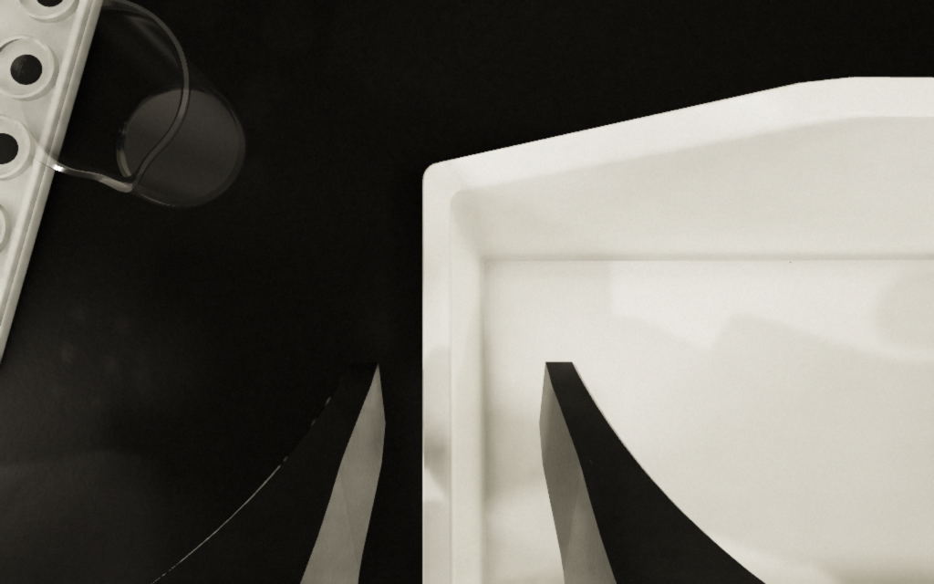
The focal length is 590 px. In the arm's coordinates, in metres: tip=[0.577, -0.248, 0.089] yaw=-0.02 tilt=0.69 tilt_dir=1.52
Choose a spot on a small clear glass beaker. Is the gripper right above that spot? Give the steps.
Small clear glass beaker: at (89, 72)
Spot straight below the gripper: (460, 382)
Error right in the image ≈ -0.118 m
Error up in the image ≈ 0.098 m
Image right, in the arm's axes = (cos(yaw), sin(yaw)) = (cos(-0.02), sin(-0.02)) = (1.000, -0.020)
Image up, in the arm's axes = (-sin(yaw), cos(yaw)) = (0.020, 1.000)
Move = error right · image right + error up · image up = -0.118 · (1.000, -0.020) + 0.098 · (0.020, 1.000) = (-0.116, 0.100) m
New position = tip + move = (0.577, -0.248) + (-0.116, 0.100) = (0.461, -0.148) m
Distance to move = √((-0.116)² + 0.100²) = 0.153 m
Lined up (within 0.02 m)? 0.153 ≥ 0.02, so no
